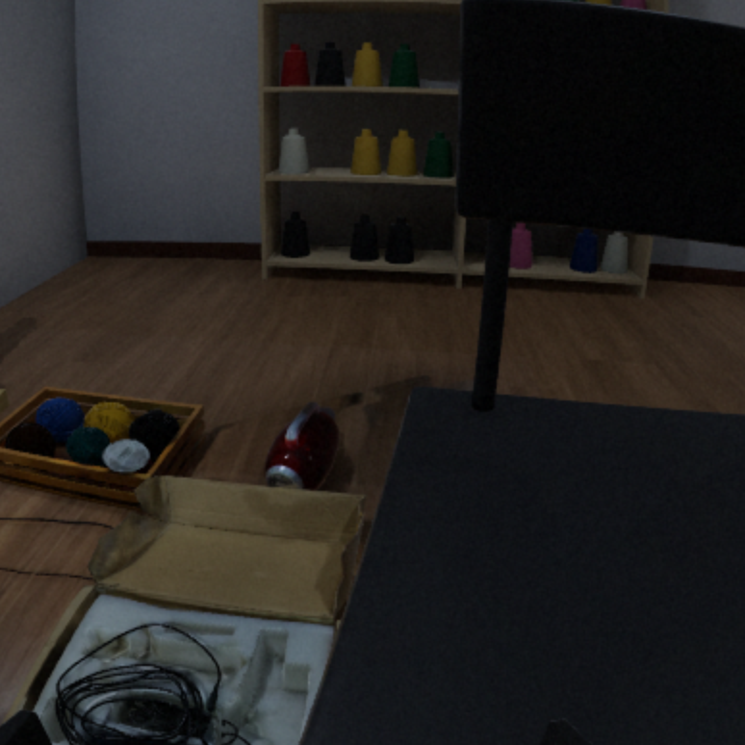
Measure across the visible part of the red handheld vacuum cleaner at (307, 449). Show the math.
True size ~ 11.9 cm
Opposite edges: (275, 439), (334, 458)
Size in pixels = sqrt((334 - 275)**2 + (458 - 439)**2) = 62 px
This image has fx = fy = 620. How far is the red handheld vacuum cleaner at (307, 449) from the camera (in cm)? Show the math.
Depth = focal length * true size / size in pixels = 620 * 11.9 / 62 = 119.0 cm
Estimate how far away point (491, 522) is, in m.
0.39
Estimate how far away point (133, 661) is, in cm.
69.1
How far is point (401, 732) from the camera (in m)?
0.24
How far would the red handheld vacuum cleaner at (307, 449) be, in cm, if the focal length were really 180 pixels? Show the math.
Depth = focal length * true size / size in pixels = 180 * 11.9 / 62 = 34.5 cm
